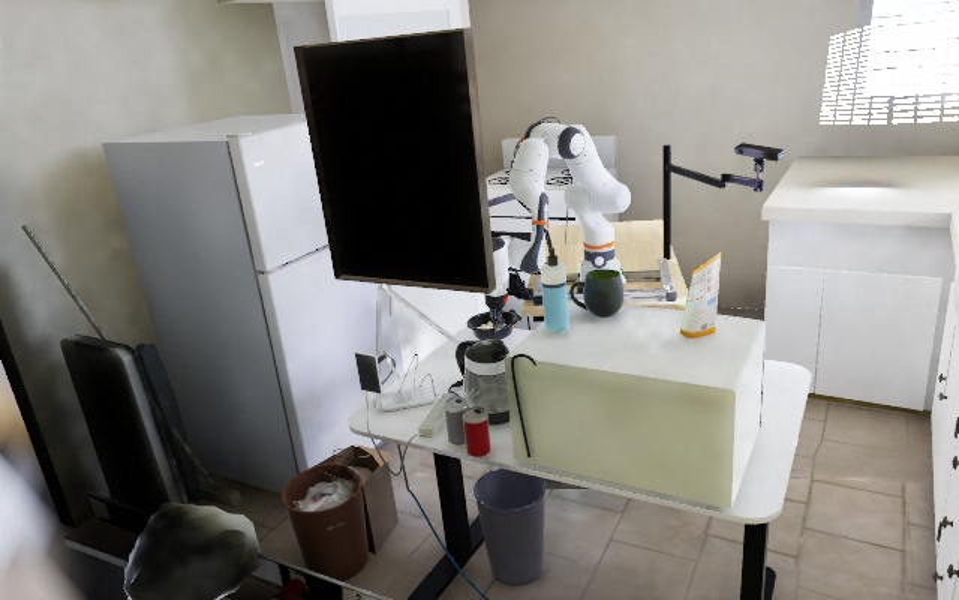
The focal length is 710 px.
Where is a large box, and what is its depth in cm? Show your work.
Position in the image: (640, 428)
Opposite edges: (506, 387), (761, 415)
Size in pixels = √((761 - 506)² + (415 - 387)²) = 257 px
True size ≈ 61.2 cm
Depth = focal length × true size / size in pixels = 710 × 61.2 / 257 = 169.1 cm
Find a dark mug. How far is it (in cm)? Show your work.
Position in the image: (598, 303)
Opposite edges: (569, 293), (624, 293)
Size in pixels = 624 - 569 = 55 px
True size ≈ 14.4 cm
Depth = focal length × true size / size in pixels = 710 × 14.4 / 55 = 185.9 cm
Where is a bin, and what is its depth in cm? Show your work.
Position in the image: (502, 513)
Opposite edges: (481, 526), (543, 528)
Size in pixels = √((543 - 481)² + (528 - 526)²) = 62 px
True size ≈ 21.1 cm
Depth = focal length × true size / size in pixels = 710 × 21.1 / 62 = 241.6 cm
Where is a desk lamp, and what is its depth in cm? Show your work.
Position in the image: (384, 402)
Opposite edges: (373, 404), (431, 394)
Size in pixels = √((431 - 373)² + (404 - 394)²) = 59 px
True size ≈ 18.0 cm
Depth = focal length × true size / size in pixels = 710 × 18.0 / 59 = 216.6 cm
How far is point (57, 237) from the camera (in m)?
2.809
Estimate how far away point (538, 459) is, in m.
1.763
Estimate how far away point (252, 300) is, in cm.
266.9
